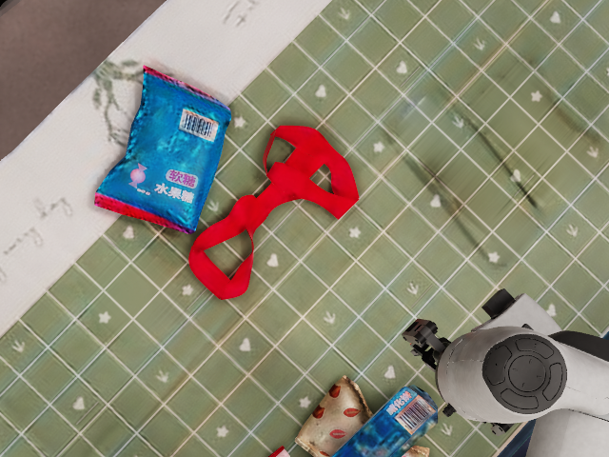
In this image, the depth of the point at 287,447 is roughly 1.73 m.
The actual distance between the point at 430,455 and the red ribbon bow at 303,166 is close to 0.39 m.
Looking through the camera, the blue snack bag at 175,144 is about 1.73 m away.
